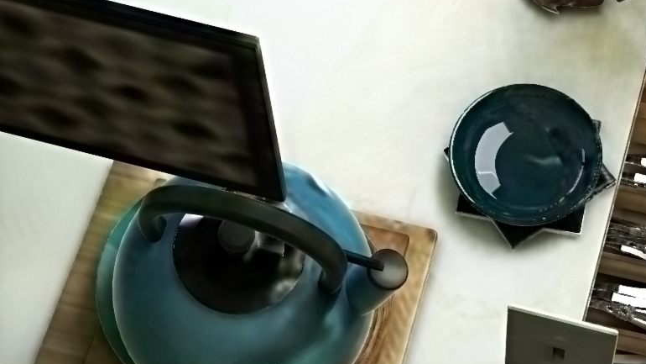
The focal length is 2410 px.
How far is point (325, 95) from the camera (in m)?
2.071
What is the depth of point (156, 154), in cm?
141.8
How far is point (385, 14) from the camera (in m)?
2.104
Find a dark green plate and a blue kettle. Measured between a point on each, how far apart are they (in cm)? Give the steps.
Dark green plate: at (516, 163), depth ≈ 202.4 cm
Blue kettle: at (333, 300), depth ≈ 183.7 cm
Gap across the image ≈ 17.3 cm
Depth gap = 202.4 - 183.7 = 18.7 cm
Straight-line distance = √(gap across the image² + depth gap²) = √(17.3² + 18.7²) = 25.5 cm
